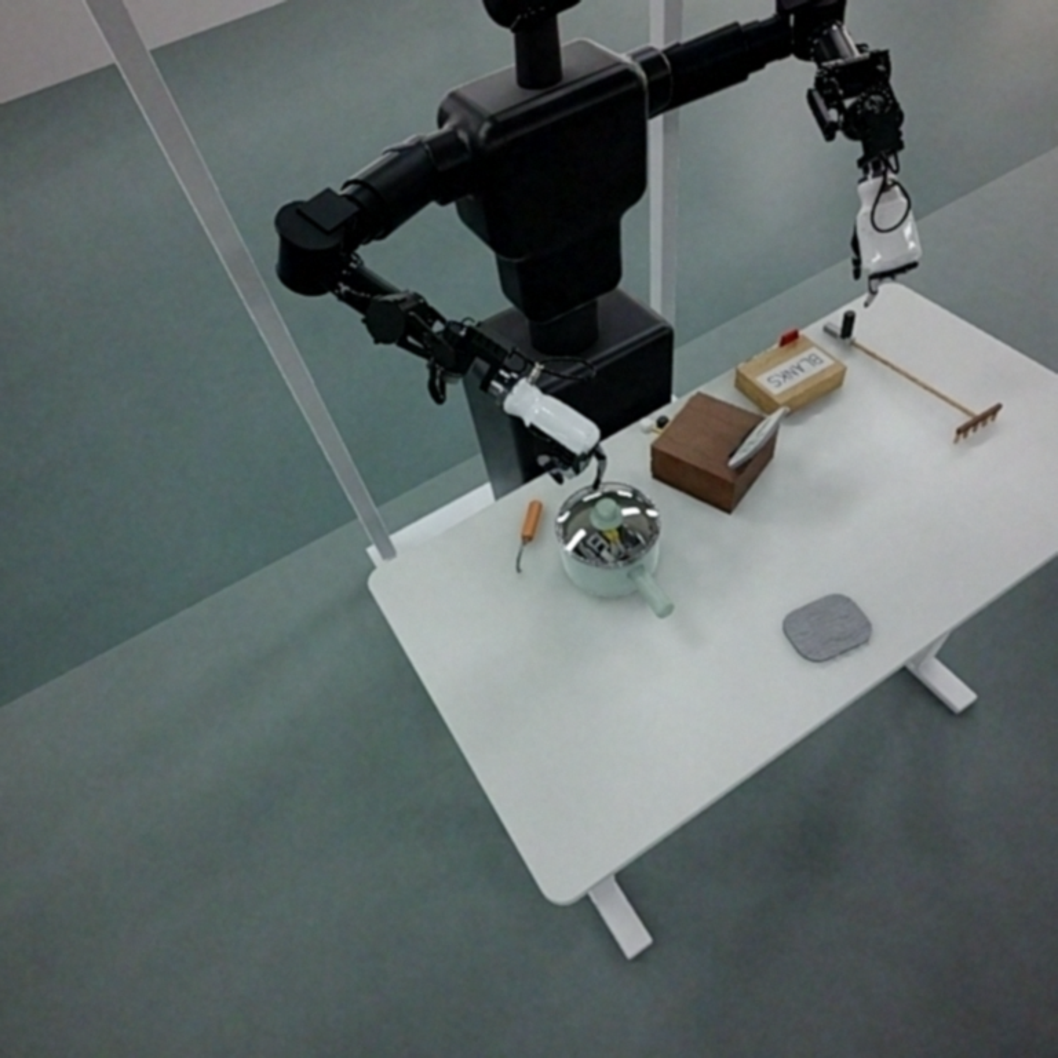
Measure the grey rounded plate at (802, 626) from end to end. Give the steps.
Actual size ≈ 11.8 cm
Endpoints: (790, 644), (862, 611)
Size in pixels = √((862 − 790)² + (644 − 611)²) = 79 px
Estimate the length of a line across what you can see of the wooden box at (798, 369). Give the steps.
Actual size ≈ 15.9 cm
Endpoints: (753, 402), (825, 351)
Size in pixels = √((825 − 753)² + (402 − 351)²) = 88 px
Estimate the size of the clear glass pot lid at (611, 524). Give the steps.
Actual size ≈ 15.4 cm
Endpoints: (556, 524), (659, 524)
Size in pixels = 659 − 556 = 103 px
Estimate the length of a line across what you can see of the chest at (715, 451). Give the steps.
Actual size ≈ 21.1 cm
Endpoints: (646, 418), (761, 473)
Size in pixels = √((761 − 646)² + (473 − 418)²) = 127 px
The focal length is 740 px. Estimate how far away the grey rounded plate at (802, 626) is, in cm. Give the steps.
Depth = focal length × actual size / size in pixels = 740 × 11.8 / 79 = 110.5 cm
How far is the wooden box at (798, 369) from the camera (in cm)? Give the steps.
Depth = focal length × actual size / size in pixels = 740 × 15.9 / 88 = 133.7 cm
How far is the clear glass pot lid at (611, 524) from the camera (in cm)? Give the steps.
Depth = focal length × actual size / size in pixels = 740 × 15.4 / 103 = 110.6 cm
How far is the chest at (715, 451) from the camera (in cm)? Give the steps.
Depth = focal length × actual size / size in pixels = 740 × 21.1 / 127 = 122.9 cm
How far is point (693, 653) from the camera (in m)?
1.075
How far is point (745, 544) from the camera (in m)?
1.172
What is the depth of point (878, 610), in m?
1.076
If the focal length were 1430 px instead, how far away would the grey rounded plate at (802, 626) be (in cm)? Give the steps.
Depth = focal length × actual size / size in pixels = 1430 × 11.8 / 79 = 213.6 cm
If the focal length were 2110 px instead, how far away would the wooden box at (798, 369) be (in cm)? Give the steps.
Depth = focal length × actual size / size in pixels = 2110 × 15.9 / 88 = 381.2 cm
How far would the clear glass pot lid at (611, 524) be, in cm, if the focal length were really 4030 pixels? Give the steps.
Depth = focal length × actual size / size in pixels = 4030 × 15.4 / 103 = 602.5 cm
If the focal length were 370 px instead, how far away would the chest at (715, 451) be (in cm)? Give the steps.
Depth = focal length × actual size / size in pixels = 370 × 21.1 / 127 = 61.5 cm
